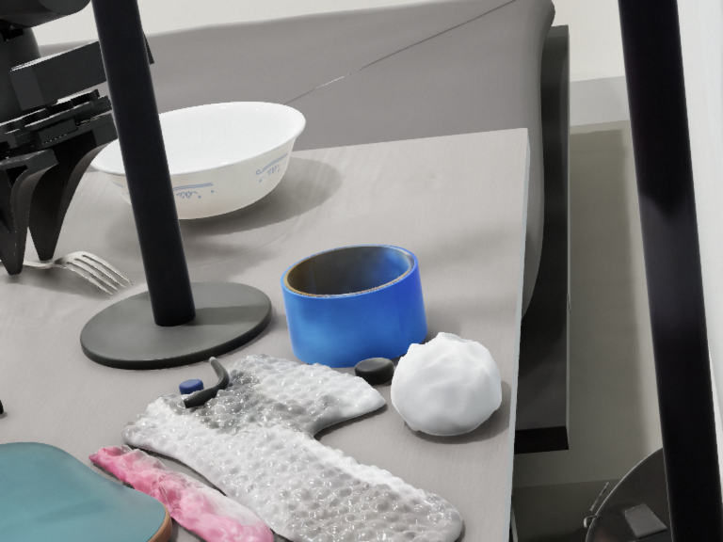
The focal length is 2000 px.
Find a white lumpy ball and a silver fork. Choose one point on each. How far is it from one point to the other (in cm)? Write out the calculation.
White lumpy ball: pixel (424, 396), depth: about 102.3 cm
Silver fork: pixel (61, 263), depth: about 131.4 cm
Gap in the image plane: about 23.9 cm
Depth gap = 131.4 - 102.3 = 29.1 cm
Total distance = sqrt(gap in the image plane^2 + depth gap^2) = sqrt(23.9^2 + 29.1^2) = 37.7 cm
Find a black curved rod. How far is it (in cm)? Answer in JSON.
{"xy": [200, 397], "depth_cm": 108.3}
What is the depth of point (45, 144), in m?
1.26
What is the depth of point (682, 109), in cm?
134.0
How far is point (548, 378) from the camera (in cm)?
225.2
